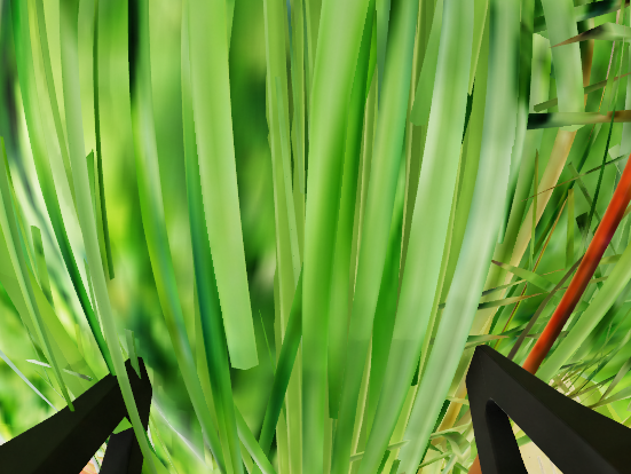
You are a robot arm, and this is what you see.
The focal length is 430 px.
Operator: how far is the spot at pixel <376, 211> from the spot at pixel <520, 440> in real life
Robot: About 11.5 cm apart.
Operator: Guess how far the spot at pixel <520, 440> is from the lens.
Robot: I'd say 13.2 cm.
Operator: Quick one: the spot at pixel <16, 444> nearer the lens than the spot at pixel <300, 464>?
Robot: Yes.
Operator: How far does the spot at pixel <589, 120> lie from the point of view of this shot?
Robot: Around 9.4 cm.
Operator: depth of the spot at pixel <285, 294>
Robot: 10.7 cm, roughly.
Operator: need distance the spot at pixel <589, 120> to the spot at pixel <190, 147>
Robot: Roughly 9.6 cm.
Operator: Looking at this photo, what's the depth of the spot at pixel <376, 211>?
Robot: Looks like 7.6 cm.
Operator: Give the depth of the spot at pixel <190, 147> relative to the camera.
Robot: Estimated at 6.4 cm.
